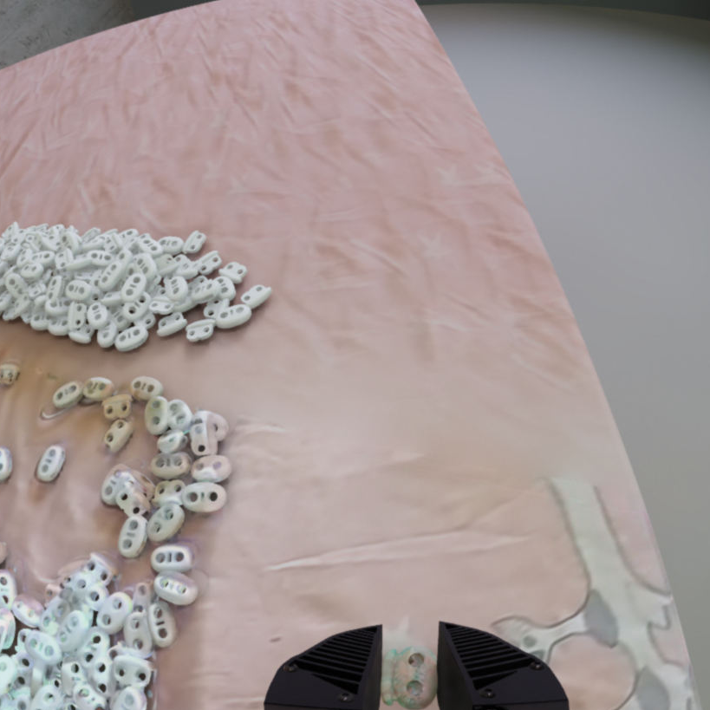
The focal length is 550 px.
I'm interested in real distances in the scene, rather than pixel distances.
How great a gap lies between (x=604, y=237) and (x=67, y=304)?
4.511 feet

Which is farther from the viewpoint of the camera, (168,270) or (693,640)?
(693,640)

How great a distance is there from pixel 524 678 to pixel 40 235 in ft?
1.44

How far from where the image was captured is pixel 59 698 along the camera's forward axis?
7.82 inches

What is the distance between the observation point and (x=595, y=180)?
1.53 meters

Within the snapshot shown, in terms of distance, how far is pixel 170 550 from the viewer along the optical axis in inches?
9.74

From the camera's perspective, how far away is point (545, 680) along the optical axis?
0.11 metres

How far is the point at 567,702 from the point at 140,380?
0.928 feet

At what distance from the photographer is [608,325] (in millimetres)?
1196

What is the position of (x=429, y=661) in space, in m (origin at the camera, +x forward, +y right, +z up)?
(0.160, 0.023, -0.100)

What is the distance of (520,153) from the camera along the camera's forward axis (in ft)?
5.37

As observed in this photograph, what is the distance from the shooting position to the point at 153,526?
0.26 metres

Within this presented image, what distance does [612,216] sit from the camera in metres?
1.43

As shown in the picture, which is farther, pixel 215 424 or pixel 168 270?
pixel 168 270

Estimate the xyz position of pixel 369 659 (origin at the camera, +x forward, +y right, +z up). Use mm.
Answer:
(132, 3, -81)

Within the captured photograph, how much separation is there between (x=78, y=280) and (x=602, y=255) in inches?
51.57

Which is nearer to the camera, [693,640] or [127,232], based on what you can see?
[127,232]
